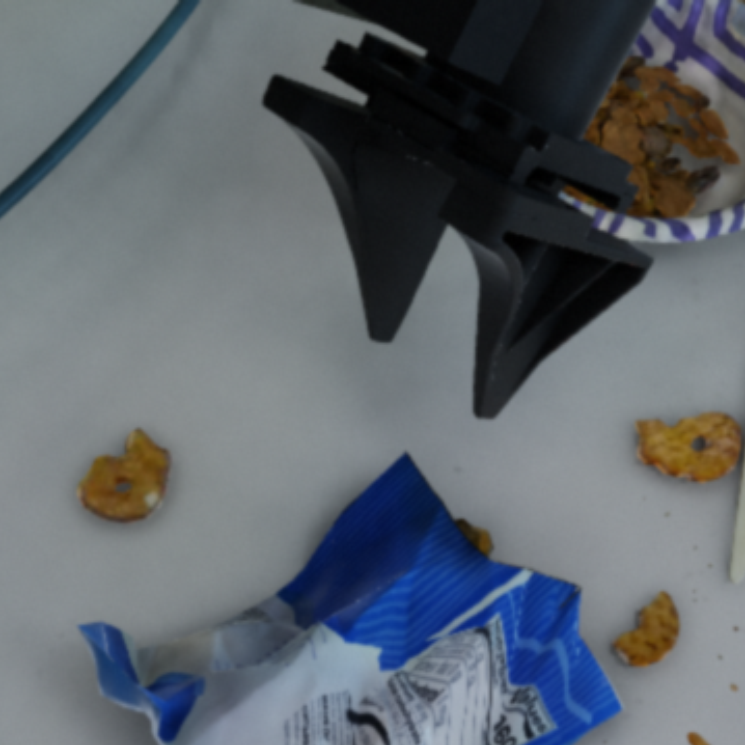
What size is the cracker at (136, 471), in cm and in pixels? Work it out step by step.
Real span ≈ 4.1 cm
Edge pixels: (99, 518), (157, 445)
Apparent span = √((157 − 99)² + (518 − 445)²) = 93 px
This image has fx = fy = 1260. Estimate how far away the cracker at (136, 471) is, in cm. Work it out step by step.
Distance from the camera = focal length × real span ÷ apparent span = 1260 × 4.1 ÷ 93 = 55.5 cm
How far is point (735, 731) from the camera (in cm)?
46.1
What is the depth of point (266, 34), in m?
0.665
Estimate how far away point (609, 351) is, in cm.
54.6
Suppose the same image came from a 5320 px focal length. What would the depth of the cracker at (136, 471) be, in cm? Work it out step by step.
Distance from the camera = focal length × real span ÷ apparent span = 5320 × 4.1 ÷ 93 = 234.5 cm
